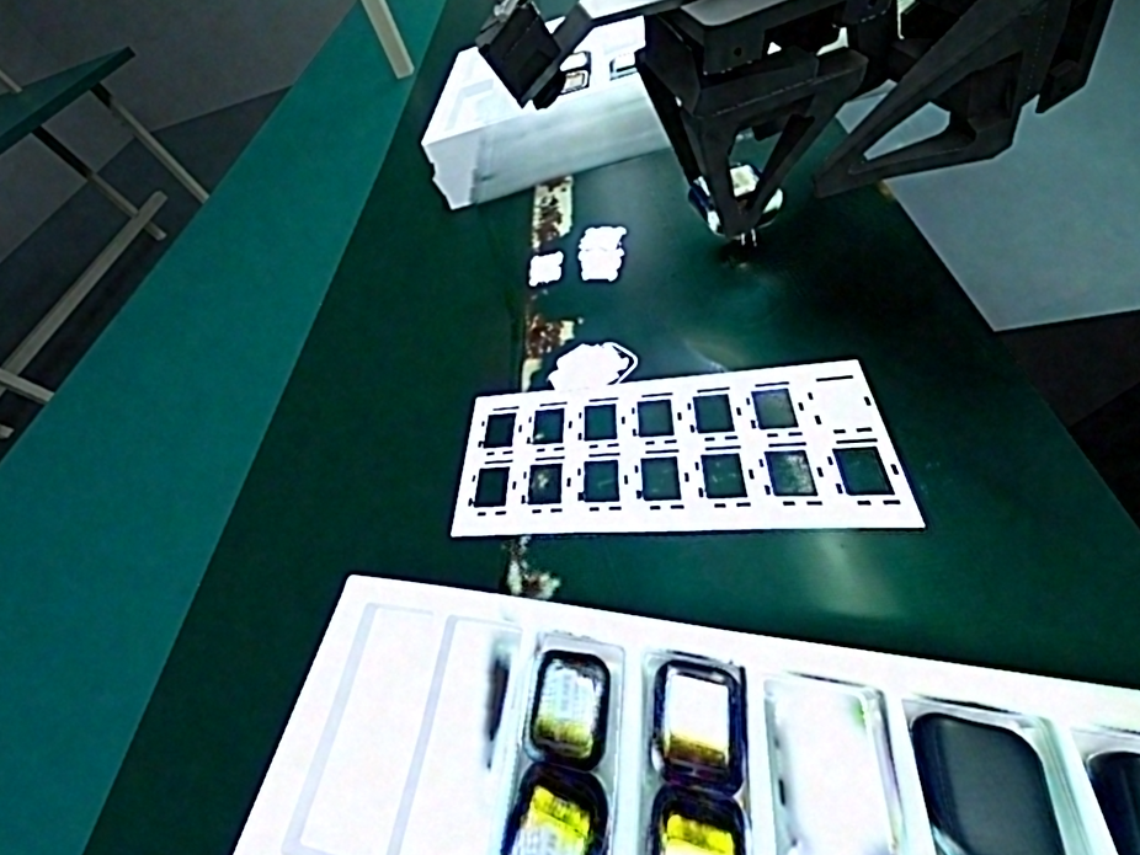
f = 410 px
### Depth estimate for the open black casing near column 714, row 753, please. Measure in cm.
18.2 cm

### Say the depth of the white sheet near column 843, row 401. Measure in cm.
27.1 cm

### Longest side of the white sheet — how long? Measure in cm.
28.1 cm

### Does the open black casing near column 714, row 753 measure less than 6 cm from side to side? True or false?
true

